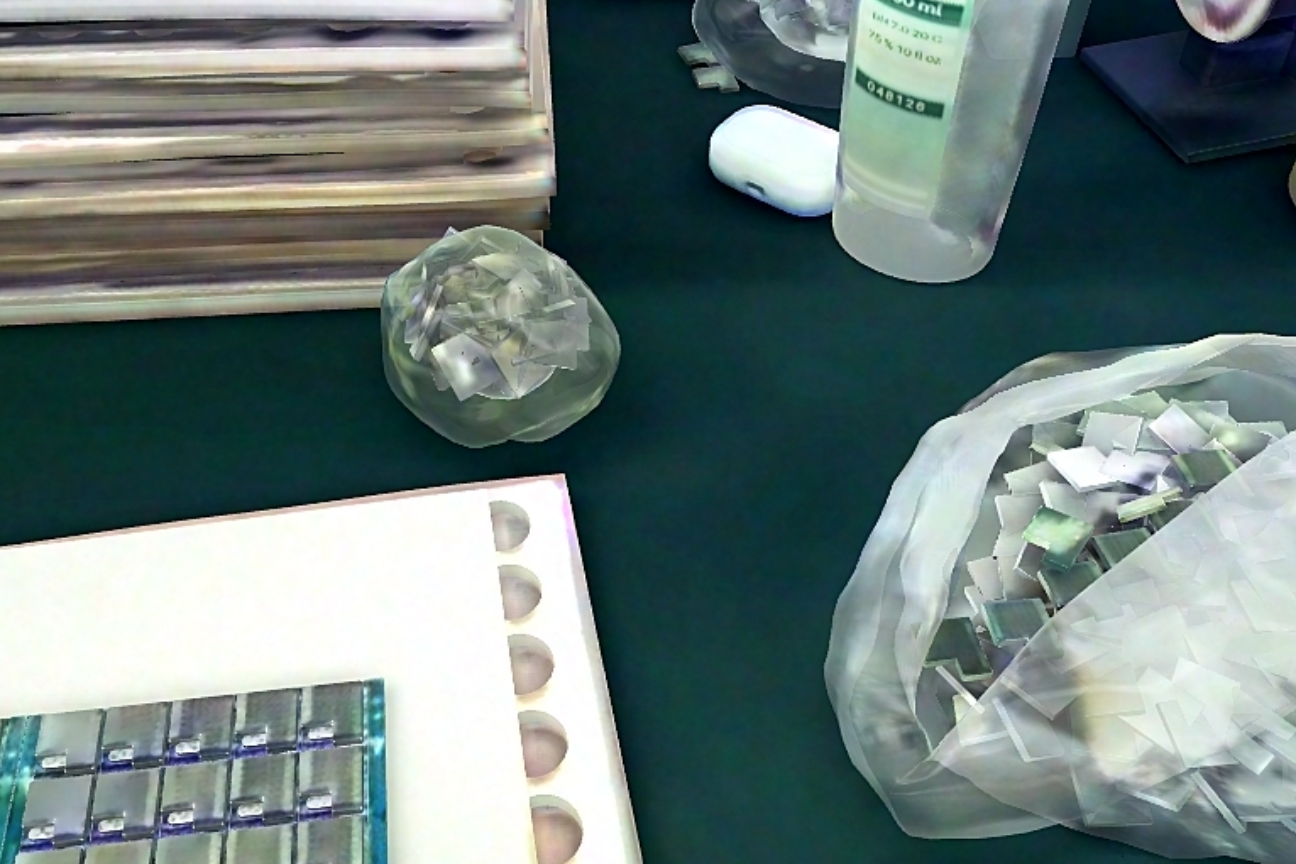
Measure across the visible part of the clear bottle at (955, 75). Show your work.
Physical size ~ 7.3 cm
Edge pixels: (846, 64), (1045, 85)
Size in pixels = sqrt((1045 - 846)**2 + (85 - 64)**2) = 200 px
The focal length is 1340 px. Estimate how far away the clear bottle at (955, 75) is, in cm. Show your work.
Distance = focal length * physical size / size in pixels = 1340 * 7.3 / 200 = 48.9 cm
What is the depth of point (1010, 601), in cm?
40.7
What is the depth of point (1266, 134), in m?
0.611
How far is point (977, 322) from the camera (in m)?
0.541
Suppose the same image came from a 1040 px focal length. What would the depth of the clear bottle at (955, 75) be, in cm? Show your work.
Distance = focal length * physical size / size in pixels = 1040 * 7.3 / 200 = 38.0 cm
